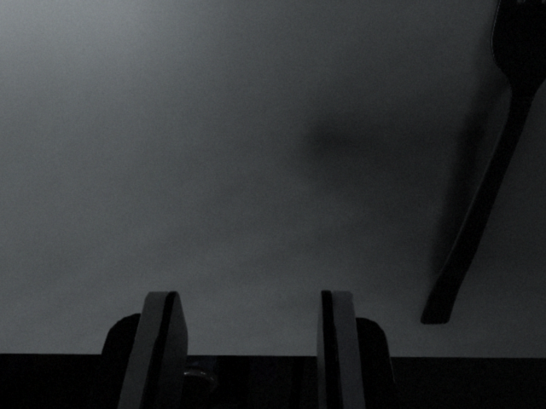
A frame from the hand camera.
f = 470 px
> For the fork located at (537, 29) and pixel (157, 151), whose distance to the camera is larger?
Pixel (157, 151).
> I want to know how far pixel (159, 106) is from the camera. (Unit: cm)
15.0 centimetres.
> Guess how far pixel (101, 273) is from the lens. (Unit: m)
0.204 metres.
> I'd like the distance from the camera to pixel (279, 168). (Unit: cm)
16.7 centimetres.
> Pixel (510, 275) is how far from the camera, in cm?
20.6 centimetres.
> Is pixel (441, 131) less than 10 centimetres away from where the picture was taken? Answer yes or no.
No.
